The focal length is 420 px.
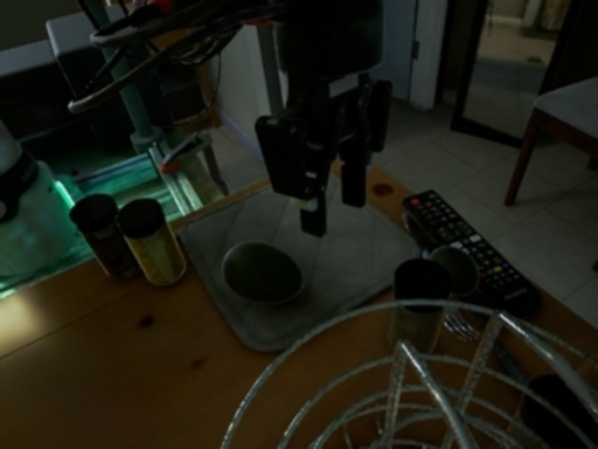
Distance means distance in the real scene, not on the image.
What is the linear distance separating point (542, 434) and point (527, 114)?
1.96m

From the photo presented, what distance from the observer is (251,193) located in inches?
21.02

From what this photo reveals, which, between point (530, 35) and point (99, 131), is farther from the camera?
point (530, 35)

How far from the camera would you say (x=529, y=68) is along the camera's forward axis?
1.77 meters

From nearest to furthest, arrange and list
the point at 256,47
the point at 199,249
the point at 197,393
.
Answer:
the point at 197,393, the point at 199,249, the point at 256,47

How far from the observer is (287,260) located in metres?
0.39

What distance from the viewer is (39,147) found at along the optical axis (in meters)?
0.71

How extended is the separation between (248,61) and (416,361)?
5.829ft

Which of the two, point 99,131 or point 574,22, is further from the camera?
point 574,22

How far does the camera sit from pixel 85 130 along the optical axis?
0.91 m

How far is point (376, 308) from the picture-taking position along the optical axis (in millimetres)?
203

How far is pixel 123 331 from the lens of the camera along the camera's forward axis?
0.41m

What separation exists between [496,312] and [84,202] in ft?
1.34

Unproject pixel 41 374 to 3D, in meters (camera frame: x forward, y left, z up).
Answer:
(0.388, 0.241, -0.140)

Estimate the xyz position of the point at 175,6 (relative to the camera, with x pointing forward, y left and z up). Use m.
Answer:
(0.264, 0.078, 0.139)

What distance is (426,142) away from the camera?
6.816 feet

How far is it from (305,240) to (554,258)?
4.528ft
